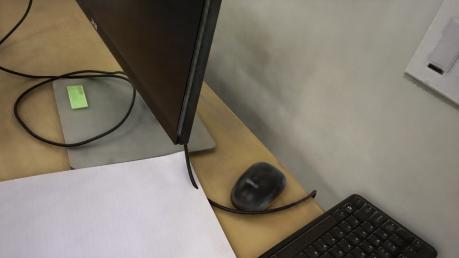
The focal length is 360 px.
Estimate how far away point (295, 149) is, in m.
0.715
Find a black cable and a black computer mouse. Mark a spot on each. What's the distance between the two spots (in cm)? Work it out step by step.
Black cable: at (32, 134), depth ~ 55.5 cm
Black computer mouse: at (258, 186), depth ~ 51.7 cm
Gap across the image ~ 35.2 cm
Depth gap = 55.5 - 51.7 = 3.8 cm
Total distance = sqrt(gap across the image**2 + depth gap**2) = sqrt(35.2**2 + 3.8**2) = 35.4 cm
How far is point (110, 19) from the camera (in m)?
0.452
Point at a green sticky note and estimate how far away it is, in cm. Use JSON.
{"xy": [73, 94], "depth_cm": 63.8}
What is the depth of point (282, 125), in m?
0.734
